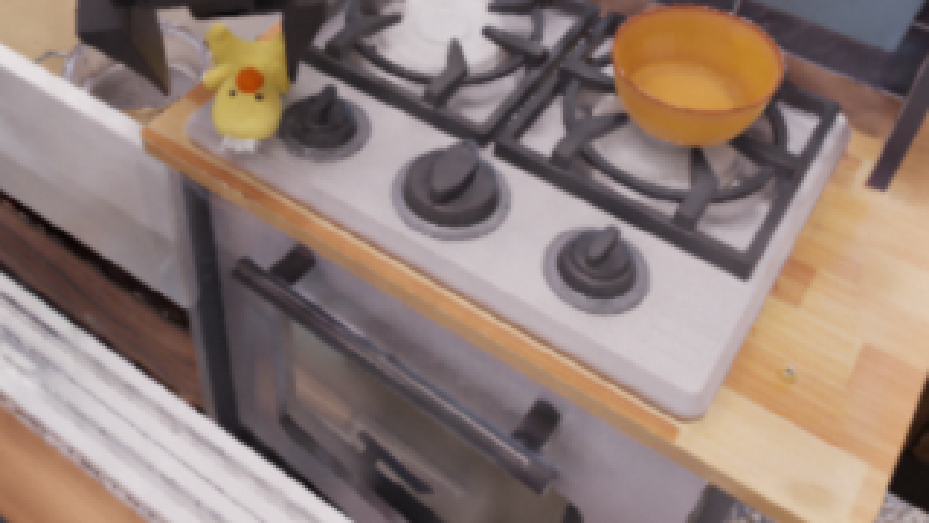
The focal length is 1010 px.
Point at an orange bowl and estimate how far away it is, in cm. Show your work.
Location: (672, 59)
Endpoints: (612, 75), (783, 75)
Apparent size = 783 − 612 = 171 px
Actual size ≈ 8.3 cm
Distance = focal length × actual size ÷ apparent size = 1010 × 8.3 ÷ 171 = 49.0 cm
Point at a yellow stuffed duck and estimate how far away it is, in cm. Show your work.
Location: (239, 71)
Endpoints: (203, 86), (287, 92)
Apparent size = √((287 − 203)² + (92 − 86)²) = 84 px
Actual size ≈ 4.4 cm
Distance = focal length × actual size ÷ apparent size = 1010 × 4.4 ÷ 84 = 52.9 cm
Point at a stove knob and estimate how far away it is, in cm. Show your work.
Location: (454, 169)
Endpoints: (406, 203), (495, 173)
Apparent size = √((495 − 406)² + (203 − 173)²) = 94 px
Actual size ≈ 4.7 cm
Distance = focal length × actual size ÷ apparent size = 1010 × 4.7 ÷ 94 = 50.5 cm
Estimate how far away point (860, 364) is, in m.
0.45
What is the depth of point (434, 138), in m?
0.53
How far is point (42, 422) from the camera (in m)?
0.40
